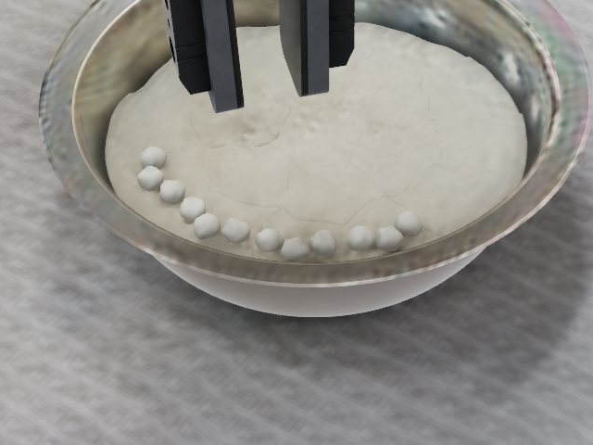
distance from the cream food @ x=311, y=142 to pixel x=306, y=75: 6.4 centimeters
distance camera to the cream food @ x=311, y=142: 66.6 centimeters
camera range to pixel x=497, y=157: 66.2 centimeters
pixel x=306, y=75 depth from viewpoint: 60.3 centimeters
pixel x=414, y=382 ↔ pixel x=497, y=157 distance: 6.3 centimeters
pixel x=365, y=147 range from camera: 66.4 centimeters
true distance pixel x=22, y=172 to pixel x=344, y=360: 10.8 centimeters
